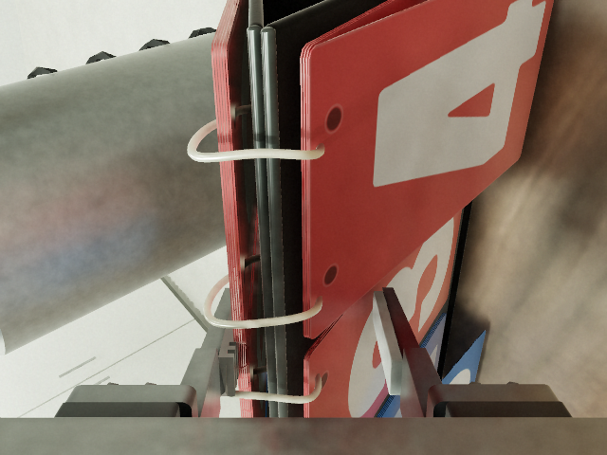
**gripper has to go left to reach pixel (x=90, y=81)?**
yes

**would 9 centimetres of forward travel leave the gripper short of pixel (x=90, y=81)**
yes

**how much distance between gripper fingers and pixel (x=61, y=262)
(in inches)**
~7.9 inches

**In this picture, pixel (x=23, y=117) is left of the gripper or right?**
left

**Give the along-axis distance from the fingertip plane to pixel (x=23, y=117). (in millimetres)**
~167 millimetres

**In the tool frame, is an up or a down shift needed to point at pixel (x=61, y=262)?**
down

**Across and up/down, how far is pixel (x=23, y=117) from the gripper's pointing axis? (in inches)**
left: 6.4 inches, up: 1.4 inches

